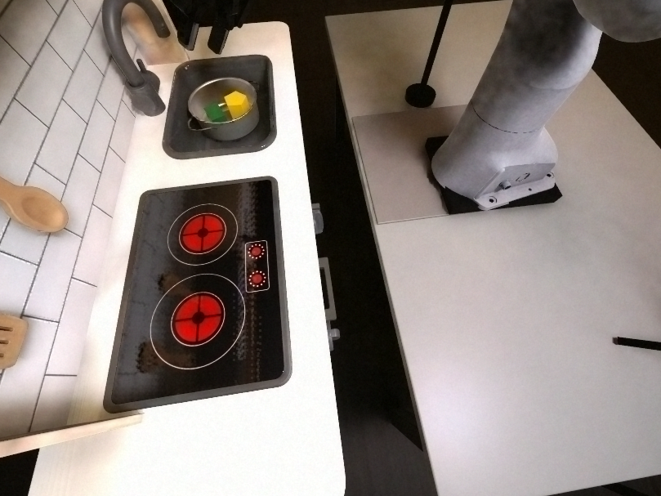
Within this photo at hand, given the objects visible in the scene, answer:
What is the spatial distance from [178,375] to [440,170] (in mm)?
505

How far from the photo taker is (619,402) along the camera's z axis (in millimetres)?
392

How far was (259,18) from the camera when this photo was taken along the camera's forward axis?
5.140 ft

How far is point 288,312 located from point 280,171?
8.31 inches

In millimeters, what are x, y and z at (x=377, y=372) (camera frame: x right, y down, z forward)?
(134, 356, 808)

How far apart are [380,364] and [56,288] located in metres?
0.740

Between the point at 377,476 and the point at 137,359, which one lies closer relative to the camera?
the point at 137,359

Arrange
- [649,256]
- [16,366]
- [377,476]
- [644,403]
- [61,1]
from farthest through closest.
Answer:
[377,476] → [649,256] → [644,403] → [61,1] → [16,366]

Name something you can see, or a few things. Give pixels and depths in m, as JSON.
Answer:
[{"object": "wooden spoon", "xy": [44, 207], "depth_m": 0.258}]

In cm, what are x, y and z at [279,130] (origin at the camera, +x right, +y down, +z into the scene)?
(-8.2, -19.3, 44.9)

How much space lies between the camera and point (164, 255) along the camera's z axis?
14.07 inches

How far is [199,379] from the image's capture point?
0.298 metres

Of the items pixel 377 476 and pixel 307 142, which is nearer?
pixel 377 476

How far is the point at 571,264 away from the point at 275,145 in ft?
1.765

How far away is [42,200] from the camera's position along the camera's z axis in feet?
0.835

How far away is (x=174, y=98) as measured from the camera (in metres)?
0.478

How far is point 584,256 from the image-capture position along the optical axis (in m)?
0.481

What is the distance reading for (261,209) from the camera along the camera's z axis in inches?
15.09
